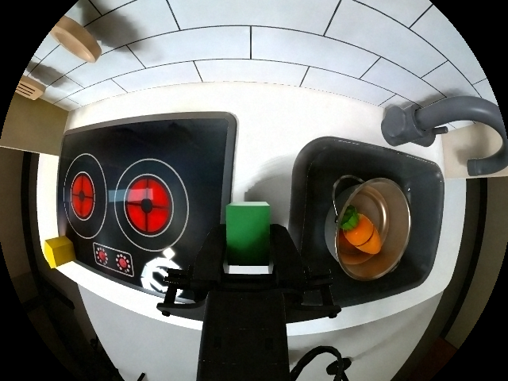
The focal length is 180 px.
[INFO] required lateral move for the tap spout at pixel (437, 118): right
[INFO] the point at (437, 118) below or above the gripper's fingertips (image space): above
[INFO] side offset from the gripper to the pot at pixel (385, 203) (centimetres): right: 19.1
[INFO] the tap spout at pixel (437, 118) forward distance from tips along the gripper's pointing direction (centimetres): 1.3
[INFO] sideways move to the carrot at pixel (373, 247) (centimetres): right: 15.2
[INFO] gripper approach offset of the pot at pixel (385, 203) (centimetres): 7.2
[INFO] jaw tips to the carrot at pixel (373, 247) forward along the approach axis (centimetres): 2.1
